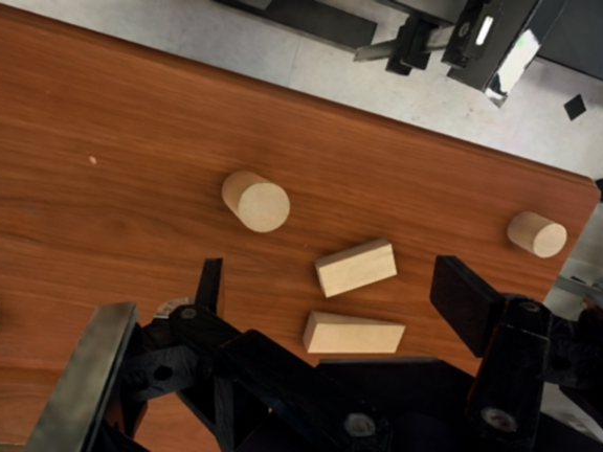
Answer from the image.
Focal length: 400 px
(1) Is the separation between the short wooden cylinder at 521,228 and the tool tip below 4.8 in? Return a boolean.
Solution: false
(2) How much do the fingers need to go left or right to get in line with the tall wooden cylinder at 258,195, in inches? Reply in plain English.
Solution: I need to move sideways to line up with the tall wooden cylinder at 258,195, and the move is 1.1 in to the left.
(3) Sideways distance, fingertips to the long wooden block at 359,338, in inches? Reply in plain English.
Solution: The sideways correction needed to align the end effector with the long wooden block at 359,338 is 2.4 in to the right.
(4) How much should the claw move across and up or down to aim at the wooden block at 343,273, in inches? Reply in plain English.
Solution: Aiming the tool tip at the wooden block at 343,273 without moving forward requires 1.6 in to the right and 2.7 in down.
(5) what correction lines the end effector up with the point at 506,44? horizontal and vertical
(Unit: inches) Reply in plain English.
Solution: Relative to where the gripper currently aims, the point at 506,44 lies 6.5 in to the right and 3.9 in up.
(6) For the fingers to point straight at the point at 363,268, how much horizontal and vertical travel is needed, in inches? Reply in plain English.
Solution: The planar move that aligns the end effector with the point at 363,268 is 2.2 in to the right and 2.6 in down.
